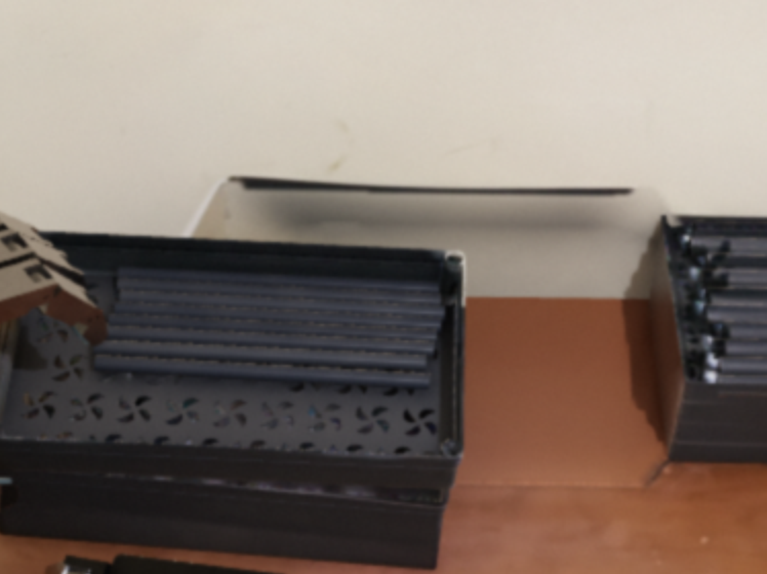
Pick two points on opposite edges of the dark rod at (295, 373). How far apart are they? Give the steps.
Real span ≈ 25.5 cm
Opposite edges: (94, 363), (428, 381)
Apparent span = √((428 - 94)² + (381 - 363)²) = 334 px
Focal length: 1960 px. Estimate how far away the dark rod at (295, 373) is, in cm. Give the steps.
Distance from the camera = focal length · real span / apparent span = 1960 · 25.5 / 334 = 149.6 cm
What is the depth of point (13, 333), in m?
1.502
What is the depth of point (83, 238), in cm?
153.7
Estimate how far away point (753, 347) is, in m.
1.547
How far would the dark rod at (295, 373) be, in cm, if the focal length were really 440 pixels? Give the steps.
Distance from the camera = focal length · real span / apparent span = 440 · 25.5 / 334 = 33.6 cm
